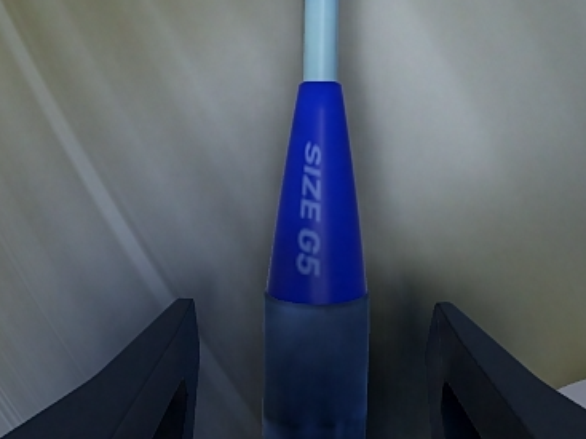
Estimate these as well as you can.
Between the spot at (197, 340) and the spot at (444, 139), what's closest to the camera?
the spot at (197, 340)

what is distance of the spot at (483, 273) to the camera
about 5.6 inches

How far does the blue badminton racket at pixel (310, 361) lie from the point of view of this shot?
about 4.9 inches

does the camera sit more than 2 inches from the spot at (506, 337)
yes

the camera and the spot at (280, 353) less than 2.6 inches apart?
no

the depth at the spot at (42, 261)?
about 5.7 inches

Where along the depth axis is the spot at (350, 411), counting from the camera?
about 5.0 inches

